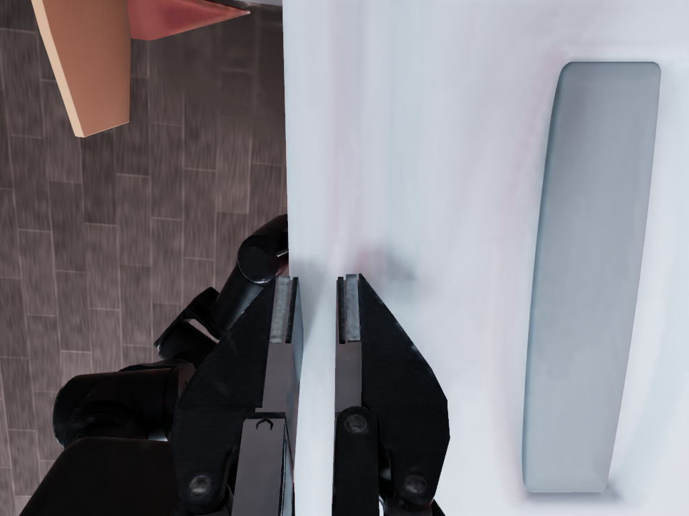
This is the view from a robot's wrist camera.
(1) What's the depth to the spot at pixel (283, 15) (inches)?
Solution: Approximately 5 in.
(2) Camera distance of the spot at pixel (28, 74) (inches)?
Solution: Somewhere near 62 in.
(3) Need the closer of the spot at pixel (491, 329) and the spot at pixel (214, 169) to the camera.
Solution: Should be the spot at pixel (491, 329).
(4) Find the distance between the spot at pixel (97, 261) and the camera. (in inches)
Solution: Its depth is about 69 in.
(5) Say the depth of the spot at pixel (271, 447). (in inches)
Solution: Maybe 4 in.
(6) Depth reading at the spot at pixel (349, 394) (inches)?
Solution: I'd estimate 4 in.
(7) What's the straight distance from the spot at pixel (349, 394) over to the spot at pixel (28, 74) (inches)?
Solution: The distance is about 72 in.
